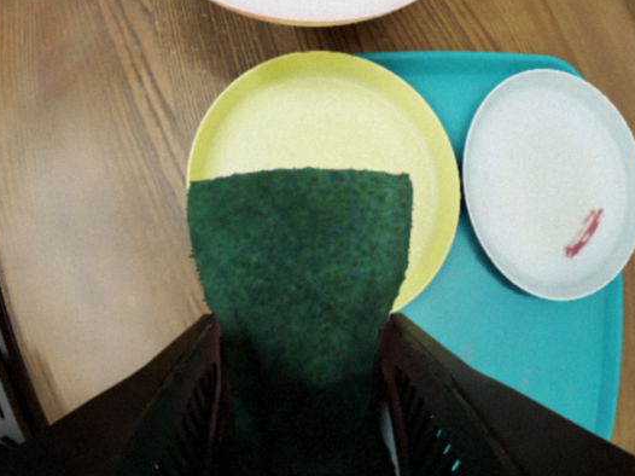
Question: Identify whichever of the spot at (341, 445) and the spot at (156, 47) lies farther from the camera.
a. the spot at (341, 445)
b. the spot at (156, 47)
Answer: b.

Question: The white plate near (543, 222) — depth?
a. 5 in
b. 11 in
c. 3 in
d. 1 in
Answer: b.

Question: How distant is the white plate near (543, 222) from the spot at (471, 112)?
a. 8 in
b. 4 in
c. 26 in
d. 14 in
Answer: b.

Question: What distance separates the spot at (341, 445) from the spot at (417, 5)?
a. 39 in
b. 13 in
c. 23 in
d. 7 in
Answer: b.

